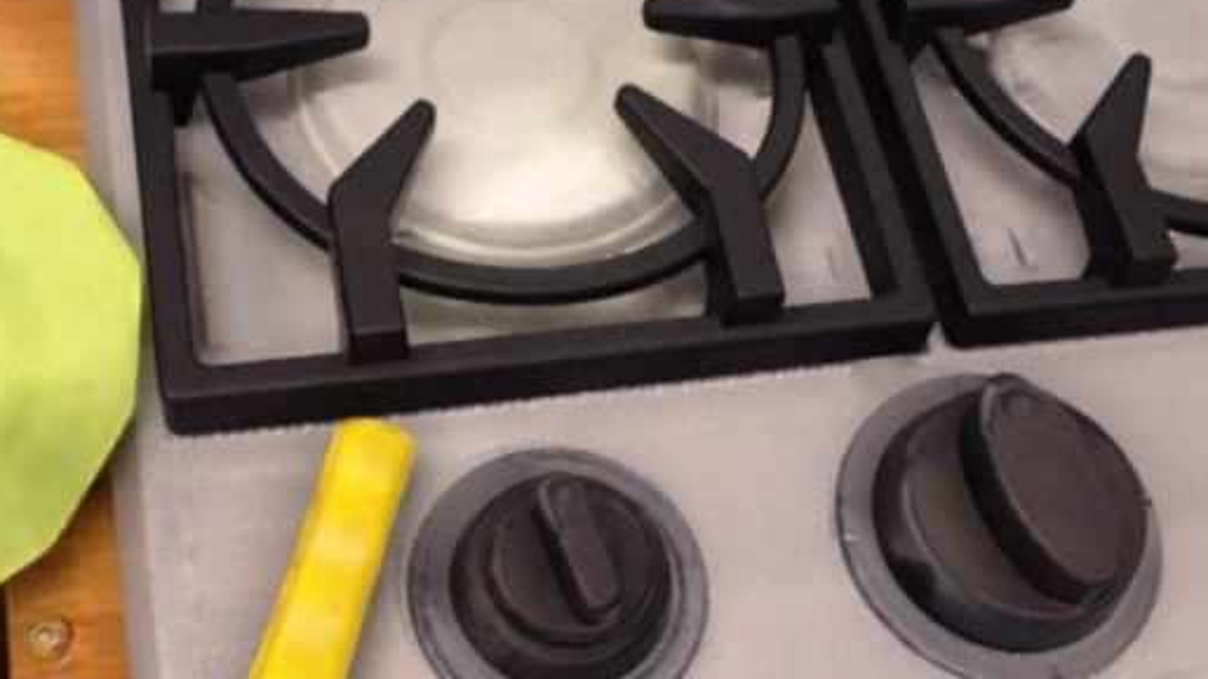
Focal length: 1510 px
width of the stove knob located at <1009, 496> in cm? Return JSON.
=> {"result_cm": 4.6}
Let me know the depth of the stove knob located at <1009, 496>. Report lengths in cm. Return JSON.
=> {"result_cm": 24.2}
